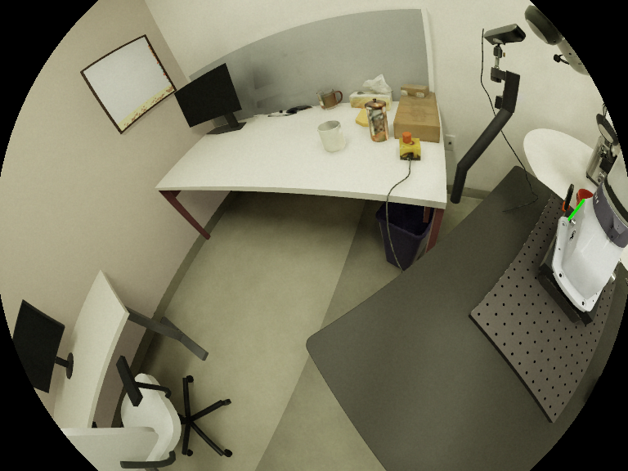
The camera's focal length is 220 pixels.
Say the depth of the large cardboard box @ column 414, row 123. The large cardboard box @ column 414, row 123 is at a depth of 0.739m.
Between the small carton @ column 413, row 90 and the jar @ column 373, row 115, how far is it? The small carton @ column 413, row 90 lies at a distance from the jar @ column 373, row 115 of about 0.404m.
Q: distance between the large cardboard box @ column 414, row 123 and the mug @ column 328, row 100? As the crow flies, the large cardboard box @ column 414, row 123 to the mug @ column 328, row 100 is 0.627m.
does the camera sit more than 1.6m from the small carton @ column 413, row 90
True or false? False
